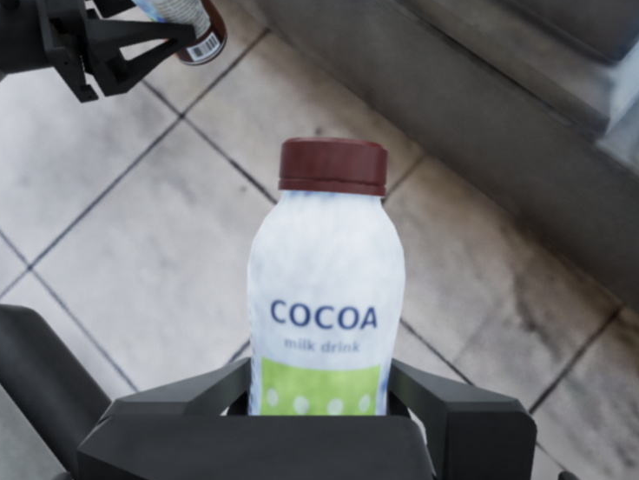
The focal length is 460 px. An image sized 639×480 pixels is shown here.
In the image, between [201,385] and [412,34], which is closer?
[201,385]

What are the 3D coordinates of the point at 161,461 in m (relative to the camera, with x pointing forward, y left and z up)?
(0.091, 0.031, -0.043)

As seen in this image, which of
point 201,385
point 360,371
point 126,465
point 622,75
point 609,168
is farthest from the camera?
point 609,168

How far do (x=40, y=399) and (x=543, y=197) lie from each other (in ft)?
1.201

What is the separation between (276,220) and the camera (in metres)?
0.147

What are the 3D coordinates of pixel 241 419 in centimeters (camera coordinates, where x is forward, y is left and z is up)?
(9.9, 1.7, -3.8)

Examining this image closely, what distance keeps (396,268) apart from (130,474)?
0.300 ft

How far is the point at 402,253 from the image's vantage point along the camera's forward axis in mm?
154

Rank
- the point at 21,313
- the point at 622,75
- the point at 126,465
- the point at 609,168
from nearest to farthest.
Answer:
the point at 126,465, the point at 622,75, the point at 609,168, the point at 21,313

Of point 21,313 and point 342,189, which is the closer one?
point 342,189

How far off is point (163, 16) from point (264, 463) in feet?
1.135

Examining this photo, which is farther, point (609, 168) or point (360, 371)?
point (609, 168)

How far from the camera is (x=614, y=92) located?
0.755ft

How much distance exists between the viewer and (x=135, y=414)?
100 mm

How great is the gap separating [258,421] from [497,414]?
0.052m

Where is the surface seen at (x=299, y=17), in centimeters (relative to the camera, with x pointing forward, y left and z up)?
(38.7, 1.6, 18.5)

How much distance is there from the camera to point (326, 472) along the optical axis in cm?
8.6

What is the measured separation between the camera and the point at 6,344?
1.026 feet

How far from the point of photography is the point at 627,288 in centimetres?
34.9

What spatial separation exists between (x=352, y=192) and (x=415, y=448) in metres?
0.077

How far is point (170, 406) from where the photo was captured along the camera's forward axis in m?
0.103

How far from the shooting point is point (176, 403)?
10.4 cm
